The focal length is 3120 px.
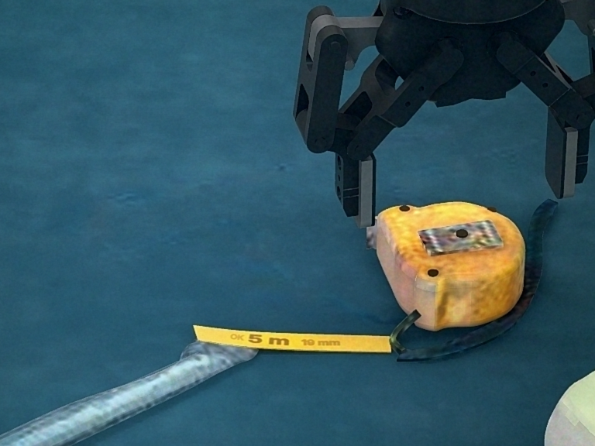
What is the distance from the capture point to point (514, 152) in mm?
1521

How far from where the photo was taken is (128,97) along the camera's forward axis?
61.46 inches

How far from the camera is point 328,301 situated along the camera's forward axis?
1.42m

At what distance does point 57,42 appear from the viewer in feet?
5.26

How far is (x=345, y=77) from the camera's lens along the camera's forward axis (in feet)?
5.17

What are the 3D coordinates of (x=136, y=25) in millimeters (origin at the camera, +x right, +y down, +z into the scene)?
(-83, -103, 1618)

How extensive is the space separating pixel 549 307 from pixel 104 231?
0.21m

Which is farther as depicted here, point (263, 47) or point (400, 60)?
point (263, 47)

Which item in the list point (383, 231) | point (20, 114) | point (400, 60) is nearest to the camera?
point (400, 60)

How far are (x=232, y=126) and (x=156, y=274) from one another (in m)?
0.13

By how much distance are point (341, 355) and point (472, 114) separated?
0.687 feet

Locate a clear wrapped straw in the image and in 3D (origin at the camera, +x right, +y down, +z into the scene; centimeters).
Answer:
(180, 373), at (-5.1, 6.5, 135.7)

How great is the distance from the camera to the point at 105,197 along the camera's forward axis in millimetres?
1488

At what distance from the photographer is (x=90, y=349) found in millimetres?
1390

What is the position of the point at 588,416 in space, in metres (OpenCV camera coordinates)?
(0.118, 0.078, 1.263)

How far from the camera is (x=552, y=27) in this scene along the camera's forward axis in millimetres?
1339

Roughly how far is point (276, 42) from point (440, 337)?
0.863 ft

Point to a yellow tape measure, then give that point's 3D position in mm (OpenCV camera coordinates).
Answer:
(418, 263), at (54, 18, 1391)

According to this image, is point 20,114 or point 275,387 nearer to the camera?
point 275,387
